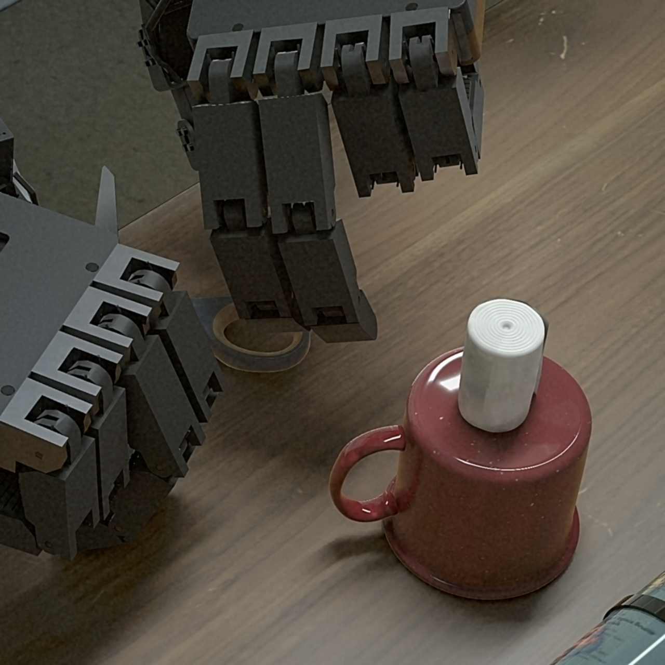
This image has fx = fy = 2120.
From where this photo was taken, how far away is the small white cylinder at (x=488, y=399)? Answer in a sentence.
Answer:
The small white cylinder at (x=488, y=399) sits 89.4 centimeters from the camera.
From where this photo was taken, how far away is the red cup at (x=516, y=506)? Answer in a sentence.
Answer:
The red cup at (x=516, y=506) sits 90.6 centimeters from the camera.
From where this photo was taken, how far away is the point at (x=481, y=619)? Answer in a sentence.
Answer:
The point at (x=481, y=619) sits 94.1 centimeters from the camera.
From where this photo was taken, how far away is the point at (x=93, y=662)? Answer in a sentence.
Answer:
The point at (x=93, y=662) sits 91.4 centimeters from the camera.
From where this photo was taken, how far away is the point at (x=376, y=218)? Answer in a sentence.
Answer:
The point at (x=376, y=218) sits 111.5 centimeters from the camera.
From where this photo was taken, how far away is the point at (x=421, y=327)? Answer in a sentence.
Answer:
The point at (x=421, y=327) sits 106.2 centimeters from the camera.
The point at (x=533, y=535) — depth? Answer in a sentence.
Answer:
From where the picture was taken, the point at (x=533, y=535) is about 92.6 centimeters away.
Tell me the distance from the camera to the point at (x=499, y=545). Answer in a sentence.
Answer:
The point at (x=499, y=545) appears at a camera distance of 92.5 centimeters.
